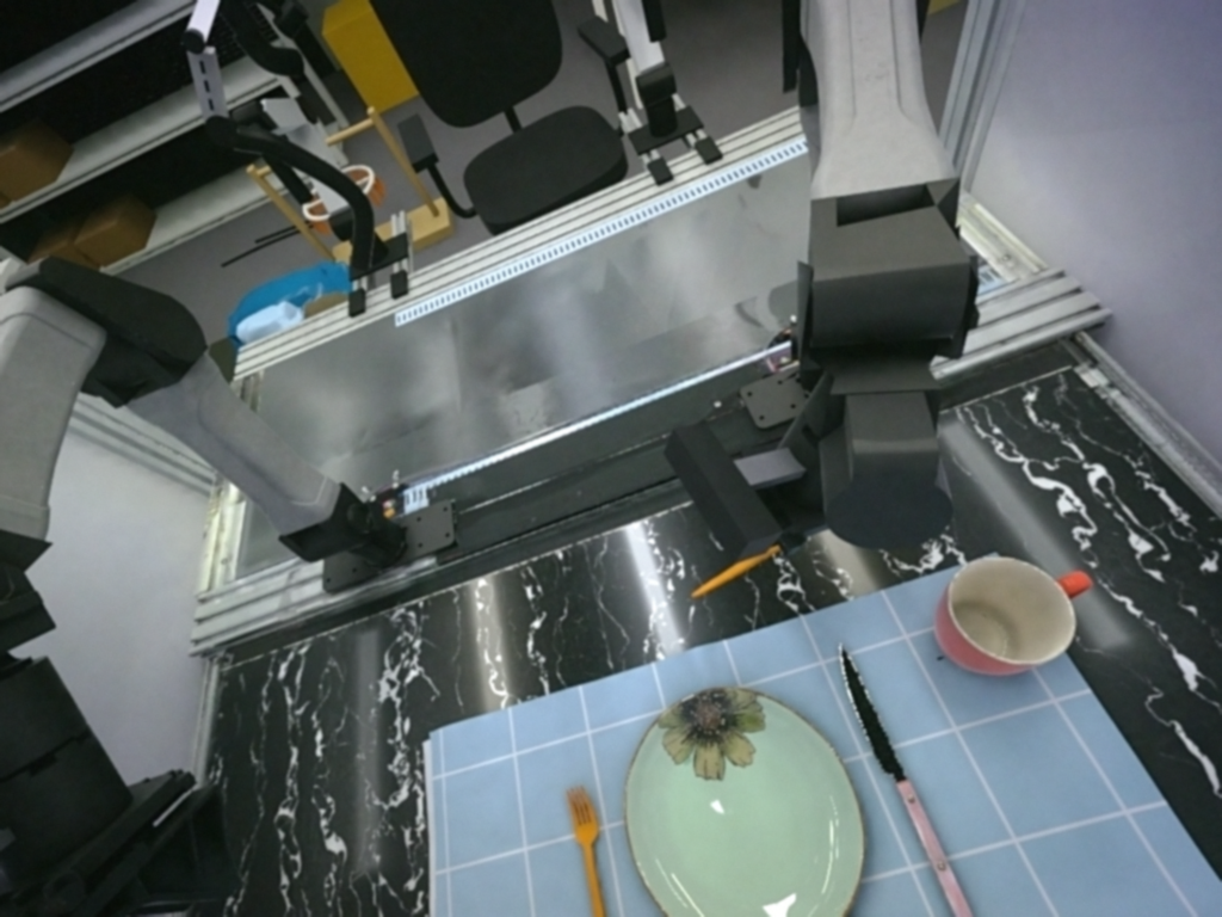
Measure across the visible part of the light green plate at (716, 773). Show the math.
True size ≈ 20.1 cm
Opposite edges: (624, 801), (858, 801)
Apparent size = 858 - 624 = 234 px
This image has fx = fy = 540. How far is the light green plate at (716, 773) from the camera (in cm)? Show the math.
Distance = focal length · true size / apparent size = 540 · 20.1 / 234 = 46.4 cm
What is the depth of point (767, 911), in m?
0.44
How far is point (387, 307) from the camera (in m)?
1.01
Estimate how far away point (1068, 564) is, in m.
0.51
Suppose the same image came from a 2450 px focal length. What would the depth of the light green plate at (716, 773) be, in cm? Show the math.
Distance = focal length · true size / apparent size = 2450 · 20.1 / 234 = 210.4 cm
